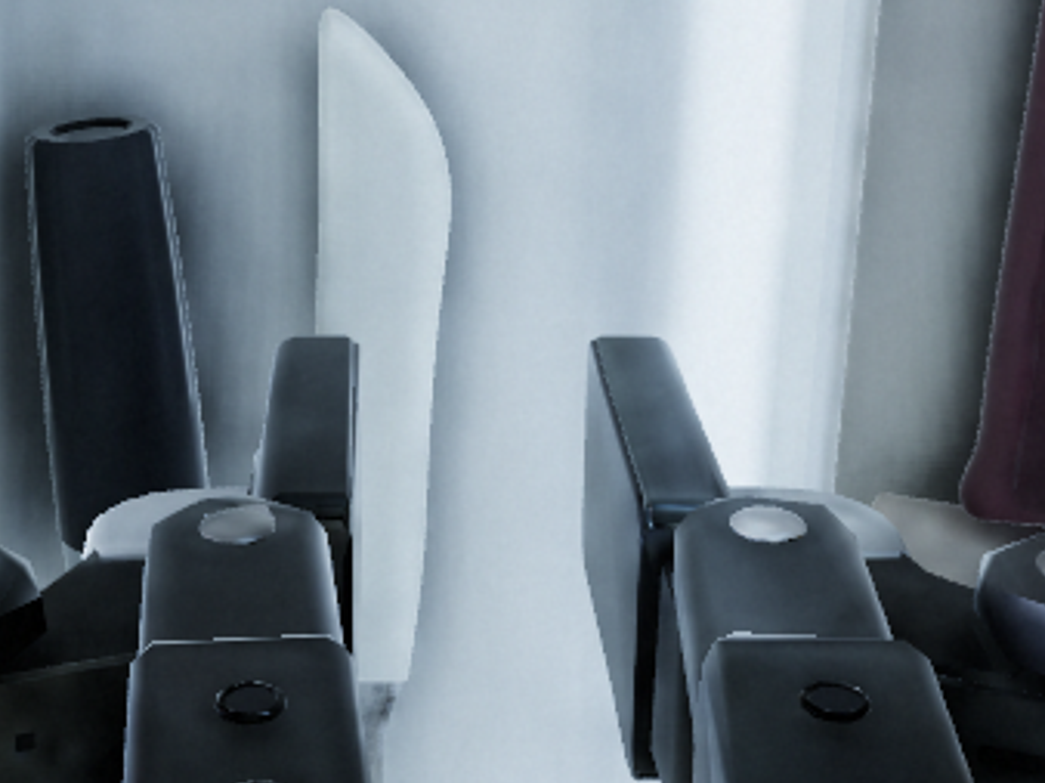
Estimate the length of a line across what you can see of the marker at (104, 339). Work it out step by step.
Actual size ≈ 1.8 cm
Edge pixels: (40, 347), (188, 330)
Size in the image = sqrt((188 - 40)^2 + (347 - 330)^2) = 149 px
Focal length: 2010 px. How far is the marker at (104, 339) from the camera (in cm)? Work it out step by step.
Depth = focal length * actual size / size in the image = 2010 * 1.8 / 149 = 24.3 cm
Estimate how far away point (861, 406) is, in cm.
25.6
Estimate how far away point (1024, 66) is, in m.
0.244
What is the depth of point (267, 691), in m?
0.102
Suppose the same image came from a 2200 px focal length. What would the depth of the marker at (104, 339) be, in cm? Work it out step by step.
Depth = focal length * actual size / size in the image = 2200 * 1.8 / 149 = 26.6 cm
